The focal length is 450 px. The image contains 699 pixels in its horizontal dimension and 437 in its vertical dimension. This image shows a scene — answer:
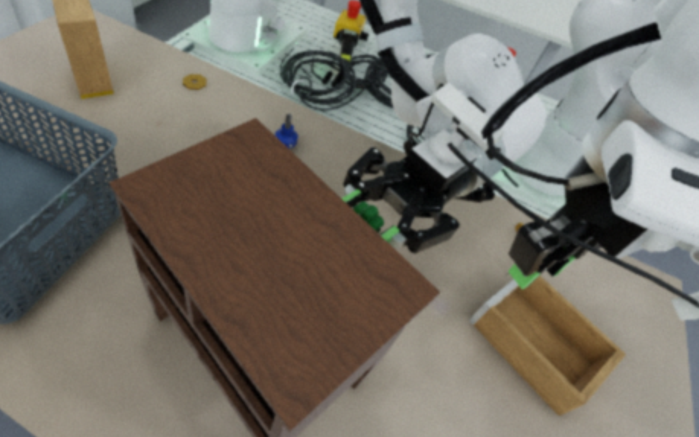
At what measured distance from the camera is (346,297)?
0.328 metres

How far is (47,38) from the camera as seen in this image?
778 millimetres

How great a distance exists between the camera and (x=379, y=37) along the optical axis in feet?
2.160

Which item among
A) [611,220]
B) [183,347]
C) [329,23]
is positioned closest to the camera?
[611,220]

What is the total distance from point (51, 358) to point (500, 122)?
51.3 centimetres

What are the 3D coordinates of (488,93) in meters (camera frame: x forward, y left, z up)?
(0.564, -0.171, 0.157)

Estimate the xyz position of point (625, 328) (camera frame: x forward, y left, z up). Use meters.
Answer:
(0.658, -0.372, -0.146)

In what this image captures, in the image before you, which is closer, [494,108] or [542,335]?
[494,108]

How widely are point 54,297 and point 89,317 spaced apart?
0.052 meters

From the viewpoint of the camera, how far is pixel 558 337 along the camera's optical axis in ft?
2.035

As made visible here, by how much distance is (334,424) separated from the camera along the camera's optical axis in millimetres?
502

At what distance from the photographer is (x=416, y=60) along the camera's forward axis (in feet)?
2.178

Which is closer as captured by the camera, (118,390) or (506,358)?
(118,390)

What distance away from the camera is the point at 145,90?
2.451 feet

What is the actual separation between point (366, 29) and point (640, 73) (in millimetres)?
1095

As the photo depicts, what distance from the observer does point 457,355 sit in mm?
580

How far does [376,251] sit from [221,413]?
0.271 metres
